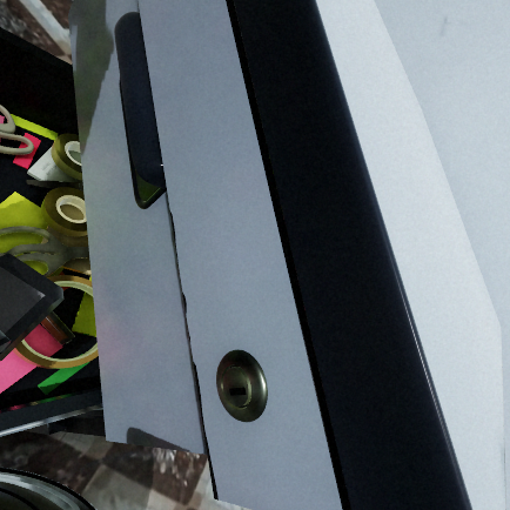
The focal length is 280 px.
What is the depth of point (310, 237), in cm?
7.4
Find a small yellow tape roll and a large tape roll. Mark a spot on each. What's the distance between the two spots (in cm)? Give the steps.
Small yellow tape roll: at (71, 229), depth: about 30.1 cm
Large tape roll: at (32, 357), depth: about 25.3 cm
Difference in the image plane: about 12.4 cm
Depth difference = 30.1 - 25.3 = 4.8 cm
Straight-line distance = sqrt(difference in the image plane^2 + depth difference^2) = sqrt(12.4^2 + 4.8^2) = 13.3 cm
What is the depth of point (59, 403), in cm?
20.6
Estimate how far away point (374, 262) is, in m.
0.064
